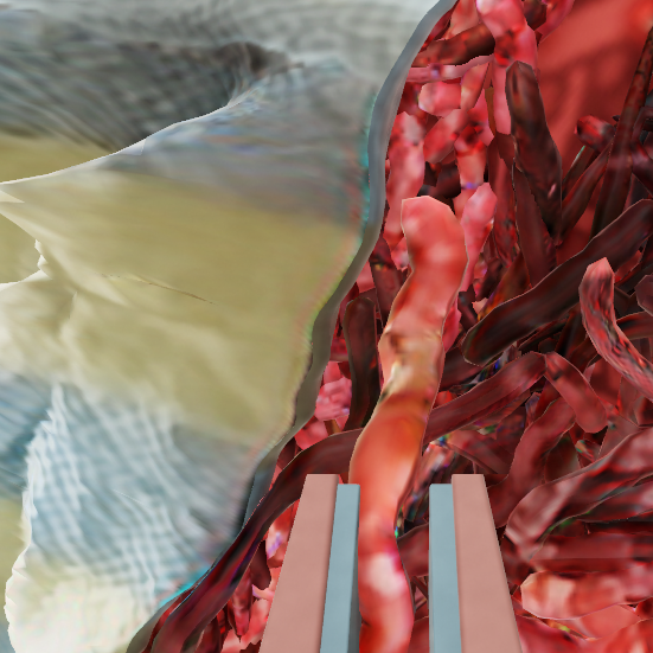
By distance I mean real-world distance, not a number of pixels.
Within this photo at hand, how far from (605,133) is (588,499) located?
95 mm

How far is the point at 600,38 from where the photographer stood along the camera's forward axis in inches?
9.91

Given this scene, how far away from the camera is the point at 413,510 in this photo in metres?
0.282

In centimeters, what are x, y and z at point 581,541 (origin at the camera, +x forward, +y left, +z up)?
(25.4, -6.5, -5.4)

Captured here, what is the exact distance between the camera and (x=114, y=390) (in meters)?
0.208

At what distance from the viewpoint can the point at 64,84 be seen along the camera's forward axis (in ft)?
0.677

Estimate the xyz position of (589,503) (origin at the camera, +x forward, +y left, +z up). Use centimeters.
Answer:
(24.6, -6.5, -4.3)

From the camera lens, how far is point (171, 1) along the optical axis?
0.205 m

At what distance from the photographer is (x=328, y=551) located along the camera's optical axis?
125mm

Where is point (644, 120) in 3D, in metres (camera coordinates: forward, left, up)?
(0.249, -0.081, 0.052)

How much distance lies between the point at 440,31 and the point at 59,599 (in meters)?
0.162

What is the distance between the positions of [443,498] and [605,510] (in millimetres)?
130

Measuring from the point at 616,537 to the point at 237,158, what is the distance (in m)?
0.136

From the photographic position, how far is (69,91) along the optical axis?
0.208 meters

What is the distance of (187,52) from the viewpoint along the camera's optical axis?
0.687ft

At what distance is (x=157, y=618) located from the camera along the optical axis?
237mm

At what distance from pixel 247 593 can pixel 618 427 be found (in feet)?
0.395

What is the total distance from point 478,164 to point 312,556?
160 millimetres
